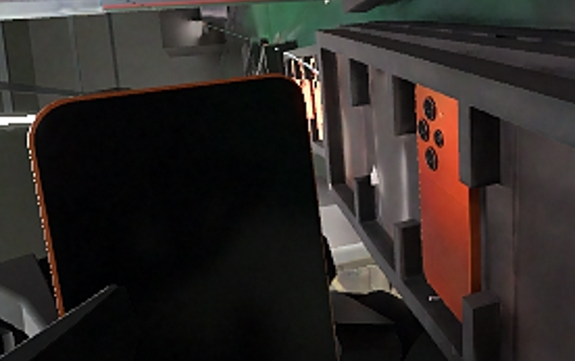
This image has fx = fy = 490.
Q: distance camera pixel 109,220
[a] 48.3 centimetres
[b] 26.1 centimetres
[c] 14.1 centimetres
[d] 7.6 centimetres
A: [c] 14.1 centimetres
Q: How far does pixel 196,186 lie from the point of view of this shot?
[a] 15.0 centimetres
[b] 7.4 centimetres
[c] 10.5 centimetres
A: [a] 15.0 centimetres
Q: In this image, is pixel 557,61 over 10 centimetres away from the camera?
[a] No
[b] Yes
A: [b] Yes
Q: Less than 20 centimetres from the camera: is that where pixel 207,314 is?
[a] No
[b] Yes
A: [b] Yes
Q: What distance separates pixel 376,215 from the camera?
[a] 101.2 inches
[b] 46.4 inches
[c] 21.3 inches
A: [c] 21.3 inches
